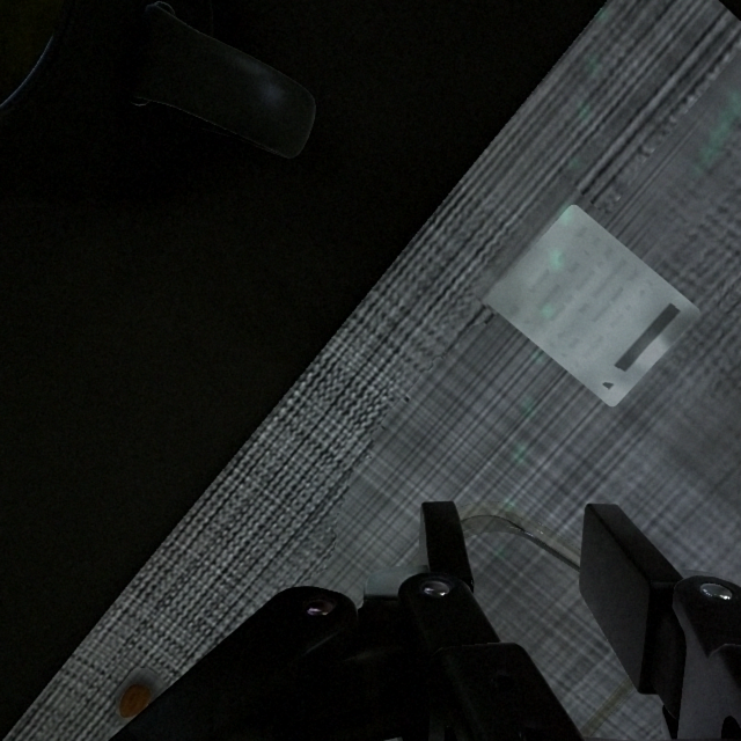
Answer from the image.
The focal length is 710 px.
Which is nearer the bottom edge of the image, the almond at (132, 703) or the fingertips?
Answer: The almond at (132, 703)
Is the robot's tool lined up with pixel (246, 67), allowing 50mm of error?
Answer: No
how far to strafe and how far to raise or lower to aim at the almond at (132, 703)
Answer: Left 127mm and down 117mm
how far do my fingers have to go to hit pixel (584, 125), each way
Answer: Right 39mm, up 103mm and forward 102mm
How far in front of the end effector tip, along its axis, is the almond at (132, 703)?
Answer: 104mm
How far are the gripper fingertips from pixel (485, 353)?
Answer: 108mm
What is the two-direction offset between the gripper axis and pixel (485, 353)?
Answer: Right 9mm and up 25mm
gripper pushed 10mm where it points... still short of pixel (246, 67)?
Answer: Yes
